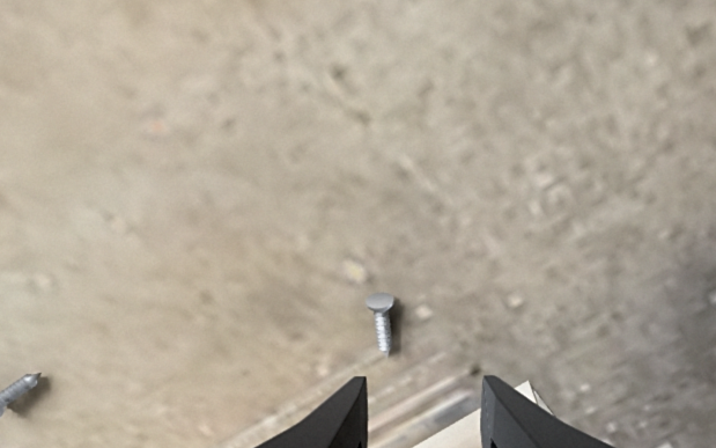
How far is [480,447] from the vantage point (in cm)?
13.7

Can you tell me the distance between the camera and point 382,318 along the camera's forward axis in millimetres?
139

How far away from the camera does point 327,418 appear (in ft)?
0.272

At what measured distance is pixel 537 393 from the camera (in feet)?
0.482

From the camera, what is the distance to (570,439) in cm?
6.9

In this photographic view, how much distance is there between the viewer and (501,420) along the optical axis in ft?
0.291

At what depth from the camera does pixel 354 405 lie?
3.58 inches
